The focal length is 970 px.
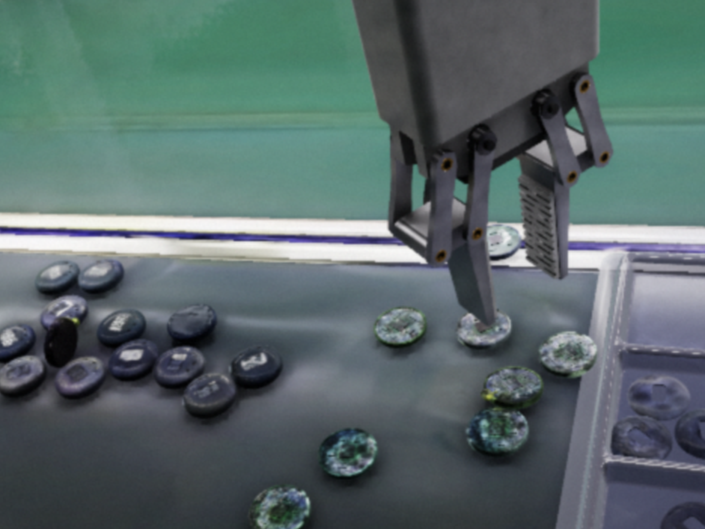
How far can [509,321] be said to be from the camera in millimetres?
504

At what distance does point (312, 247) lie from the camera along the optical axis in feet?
1.929

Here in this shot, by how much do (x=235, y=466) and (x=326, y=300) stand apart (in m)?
0.118

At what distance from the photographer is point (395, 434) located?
46.8cm

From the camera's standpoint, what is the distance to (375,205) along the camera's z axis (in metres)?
0.612

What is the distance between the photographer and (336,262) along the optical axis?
1.884ft

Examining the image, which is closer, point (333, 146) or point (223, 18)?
point (333, 146)

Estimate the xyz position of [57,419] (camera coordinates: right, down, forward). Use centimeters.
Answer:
(-15.7, 8.3, 52.0)

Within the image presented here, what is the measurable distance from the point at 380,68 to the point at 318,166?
28.1cm

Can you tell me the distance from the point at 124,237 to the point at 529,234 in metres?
0.288

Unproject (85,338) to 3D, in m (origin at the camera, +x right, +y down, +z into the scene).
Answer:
(-0.155, 0.043, 0.567)

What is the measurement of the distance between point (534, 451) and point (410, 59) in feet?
0.635

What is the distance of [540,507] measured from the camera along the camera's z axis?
42.2 centimetres

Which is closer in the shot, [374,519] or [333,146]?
[374,519]

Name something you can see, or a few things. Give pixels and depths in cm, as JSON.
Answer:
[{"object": "compartment tray", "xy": [689, 315], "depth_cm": 48.4}, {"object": "dark round disc", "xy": [618, 433], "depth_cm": 43.6}]

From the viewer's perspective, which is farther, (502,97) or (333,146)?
(333,146)

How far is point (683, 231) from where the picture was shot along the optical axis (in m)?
0.536

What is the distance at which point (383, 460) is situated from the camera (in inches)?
18.02
